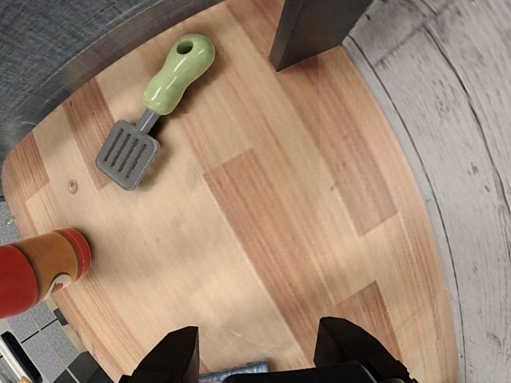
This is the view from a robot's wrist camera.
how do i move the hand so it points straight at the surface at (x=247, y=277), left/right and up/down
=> left: 0.2 cm / up: 2.0 cm
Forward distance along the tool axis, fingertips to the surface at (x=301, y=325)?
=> approx. 3.8 cm
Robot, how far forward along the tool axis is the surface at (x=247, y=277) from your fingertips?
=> approx. 3.9 cm
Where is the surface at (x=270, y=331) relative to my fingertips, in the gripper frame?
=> right: 1.3 cm / down: 1.6 cm / forward: 4.0 cm
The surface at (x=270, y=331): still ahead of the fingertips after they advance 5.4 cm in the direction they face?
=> nope
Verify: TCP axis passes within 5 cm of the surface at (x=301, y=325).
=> yep
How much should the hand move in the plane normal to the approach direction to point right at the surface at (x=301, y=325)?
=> right: 3.1 cm / down: 1.3 cm
